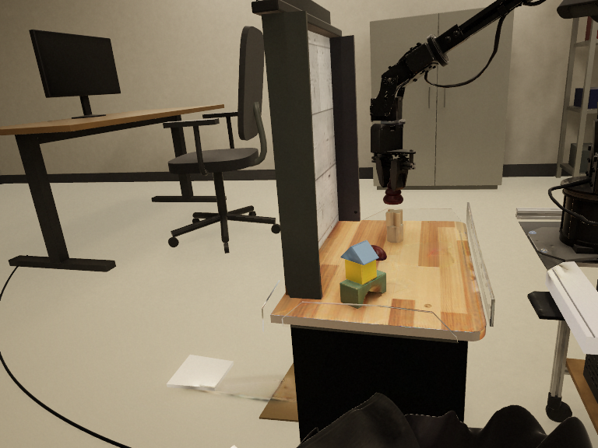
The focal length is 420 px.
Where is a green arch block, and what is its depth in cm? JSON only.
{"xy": [347, 293], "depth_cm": 53.9}
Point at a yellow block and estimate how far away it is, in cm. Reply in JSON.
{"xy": [354, 270], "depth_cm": 53.6}
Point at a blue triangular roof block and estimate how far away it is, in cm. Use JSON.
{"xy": [360, 250], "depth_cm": 53.0}
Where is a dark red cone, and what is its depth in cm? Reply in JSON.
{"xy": [394, 200], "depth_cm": 71.0}
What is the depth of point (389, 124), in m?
0.670
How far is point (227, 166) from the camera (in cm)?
217.7
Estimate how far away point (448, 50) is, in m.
0.610
